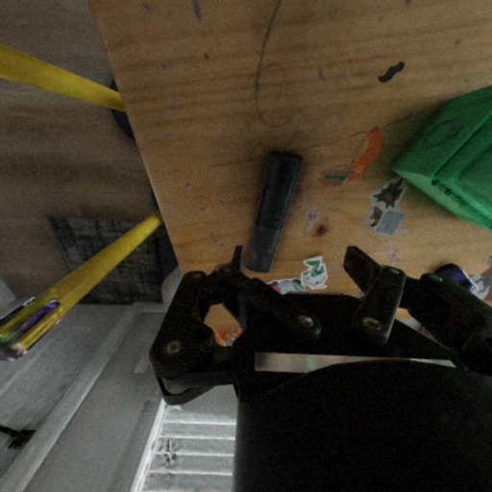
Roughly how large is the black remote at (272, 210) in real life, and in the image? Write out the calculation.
True span ≈ 14.9 cm
Edge pixels: (257, 271), (287, 151)
Span in the image = √((287 - 257)² + (271 - 151)²) = 124 px
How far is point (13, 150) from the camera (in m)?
1.053
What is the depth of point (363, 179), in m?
0.209
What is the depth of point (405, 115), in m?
0.180
